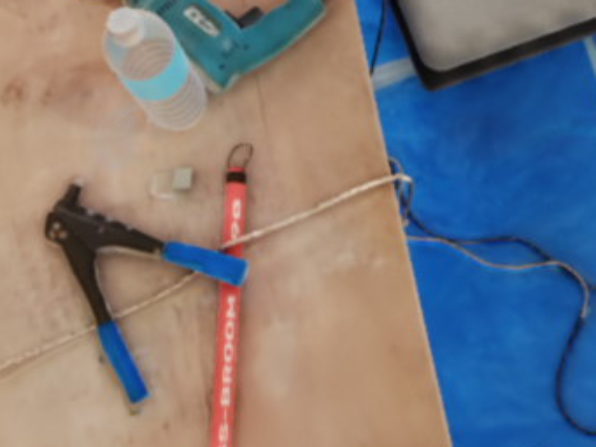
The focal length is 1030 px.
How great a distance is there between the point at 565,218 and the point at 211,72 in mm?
929

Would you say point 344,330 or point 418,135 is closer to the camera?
point 344,330

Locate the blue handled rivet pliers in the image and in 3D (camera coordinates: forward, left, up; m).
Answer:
(65,234), at (1.222, 0.274, -0.012)

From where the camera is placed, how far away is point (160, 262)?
1.23m

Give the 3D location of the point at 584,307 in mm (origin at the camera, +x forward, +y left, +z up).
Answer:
(1850, -518, -152)

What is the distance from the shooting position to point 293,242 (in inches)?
47.83

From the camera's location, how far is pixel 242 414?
1.18m

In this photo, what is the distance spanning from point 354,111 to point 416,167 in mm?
725

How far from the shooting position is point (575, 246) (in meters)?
1.89

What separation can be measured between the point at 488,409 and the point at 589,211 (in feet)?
1.35

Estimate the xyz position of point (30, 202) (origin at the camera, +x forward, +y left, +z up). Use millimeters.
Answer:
(1257, 324, 26)

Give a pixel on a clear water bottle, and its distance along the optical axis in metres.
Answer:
(158, 53), 1.048 metres

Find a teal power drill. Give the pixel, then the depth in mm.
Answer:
(207, 44), 1212 mm

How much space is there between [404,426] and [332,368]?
10.3 centimetres

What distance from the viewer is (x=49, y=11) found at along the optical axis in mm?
1307

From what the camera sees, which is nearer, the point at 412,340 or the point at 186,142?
the point at 412,340

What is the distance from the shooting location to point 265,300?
47.41 inches

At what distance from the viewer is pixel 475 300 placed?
1885 millimetres

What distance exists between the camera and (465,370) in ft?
6.11

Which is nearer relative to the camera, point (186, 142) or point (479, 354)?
point (186, 142)
